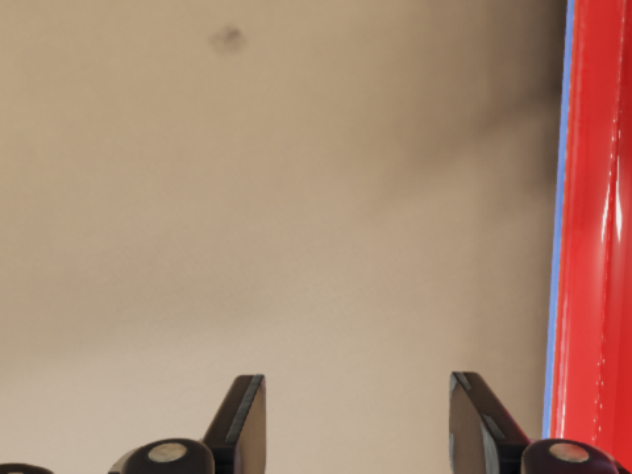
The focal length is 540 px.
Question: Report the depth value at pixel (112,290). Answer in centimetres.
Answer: It's roughly 23.3 cm from the lens.

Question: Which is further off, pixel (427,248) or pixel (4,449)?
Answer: Pixel (4,449).

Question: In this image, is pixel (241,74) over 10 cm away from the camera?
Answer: yes

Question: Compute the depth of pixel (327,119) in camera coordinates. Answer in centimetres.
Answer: Close to 21.2 cm.

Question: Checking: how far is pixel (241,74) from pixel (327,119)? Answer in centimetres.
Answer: Just about 3.9 cm.

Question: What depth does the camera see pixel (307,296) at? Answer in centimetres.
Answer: 22.1 cm.

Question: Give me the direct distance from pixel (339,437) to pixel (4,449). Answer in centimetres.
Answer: About 15.3 cm.

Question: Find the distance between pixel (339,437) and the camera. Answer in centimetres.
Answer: It's 22.5 cm away.

